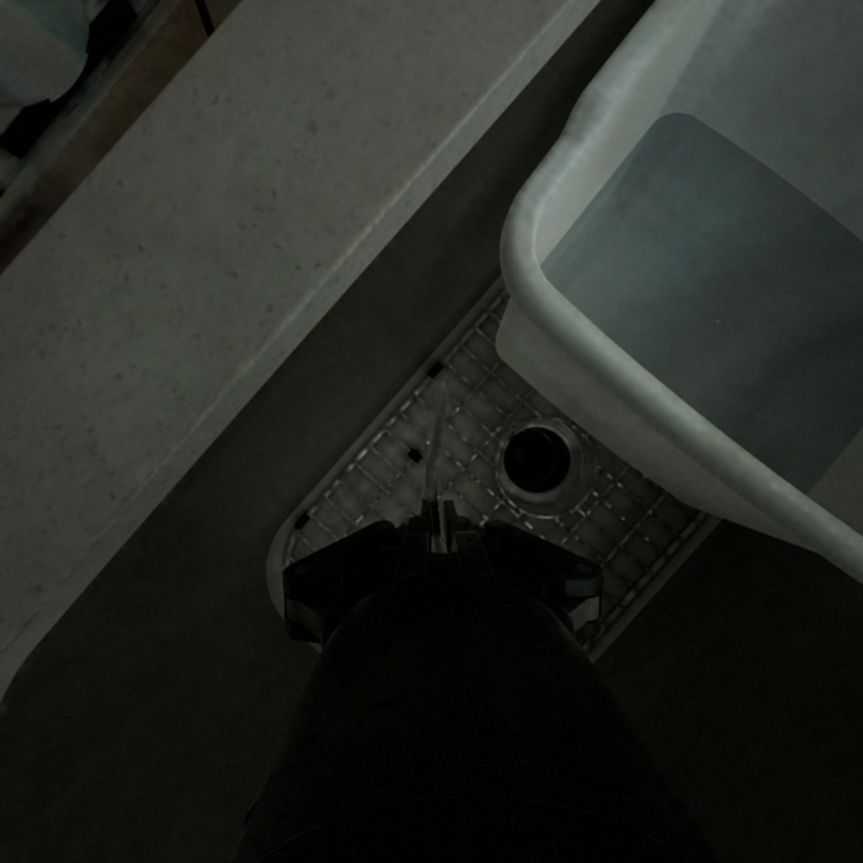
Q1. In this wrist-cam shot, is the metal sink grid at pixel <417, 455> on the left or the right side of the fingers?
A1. Left, no doubt.

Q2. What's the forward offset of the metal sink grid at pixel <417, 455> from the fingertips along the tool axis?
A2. That'd be 12.4 cm.

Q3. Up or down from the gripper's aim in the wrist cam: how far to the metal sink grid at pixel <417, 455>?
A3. Just 1.8 cm up.

